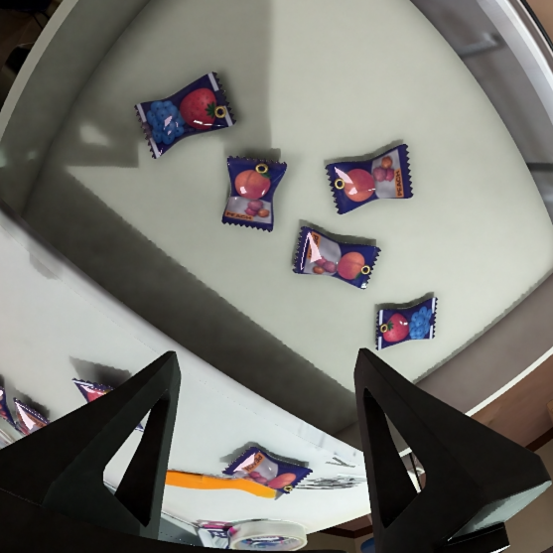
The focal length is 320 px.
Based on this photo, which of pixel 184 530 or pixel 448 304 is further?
pixel 184 530

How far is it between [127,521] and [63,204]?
232 mm

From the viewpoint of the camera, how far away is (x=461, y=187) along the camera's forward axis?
0.203 m

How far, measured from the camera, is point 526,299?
0.246 metres

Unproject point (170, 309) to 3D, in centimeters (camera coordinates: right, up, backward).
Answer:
(-8.8, -2.7, -25.6)

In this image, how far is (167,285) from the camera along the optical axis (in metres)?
0.245

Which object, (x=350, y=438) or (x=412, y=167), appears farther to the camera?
(x=350, y=438)

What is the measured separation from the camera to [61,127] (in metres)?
0.183

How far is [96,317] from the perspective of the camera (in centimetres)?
14.8

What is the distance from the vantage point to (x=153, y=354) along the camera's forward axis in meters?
0.159

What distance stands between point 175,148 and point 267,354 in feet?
0.607

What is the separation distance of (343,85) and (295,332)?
0.192 meters

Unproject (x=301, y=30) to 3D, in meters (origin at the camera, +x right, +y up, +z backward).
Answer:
(0.014, 0.153, -0.158)

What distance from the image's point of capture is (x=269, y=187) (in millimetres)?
194

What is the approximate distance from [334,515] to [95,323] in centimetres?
30.5

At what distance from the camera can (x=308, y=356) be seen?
0.914 ft

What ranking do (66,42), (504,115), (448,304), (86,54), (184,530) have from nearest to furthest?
(66,42) < (86,54) < (504,115) < (448,304) < (184,530)
